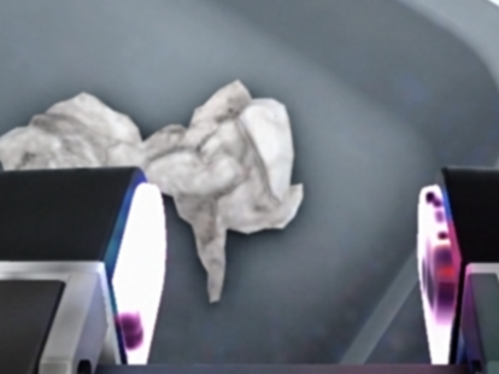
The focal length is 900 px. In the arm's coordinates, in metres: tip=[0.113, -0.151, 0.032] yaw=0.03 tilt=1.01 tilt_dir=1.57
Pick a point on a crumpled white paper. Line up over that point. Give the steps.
Crumpled white paper: pixel (239, 173)
Where the gripper would land: (281, 332)
Error right in the picture ≈ -0.014 m
Error up in the picture ≈ 0.042 m
Picture right, in the arm's axes = (cos(yaw), sin(yaw)) = (cos(0.03), sin(0.03)) = (1.000, 0.030)
Picture up, in the arm's axes = (-sin(yaw), cos(yaw)) = (-0.030, 1.000)
Move = error right × picture right + error up × picture up = -0.014 × (1.000, 0.030) + 0.042 × (-0.030, 1.000) = (-0.015, 0.042) m
Goal = tip + move = (0.113, -0.151) + (-0.015, 0.042) = (0.098, -0.109) m
Length of the move = √((-0.015)² + 0.042²) = 0.045 m
Already lined up (within 0.02 m)? 0.045 ≥ 0.02, so no
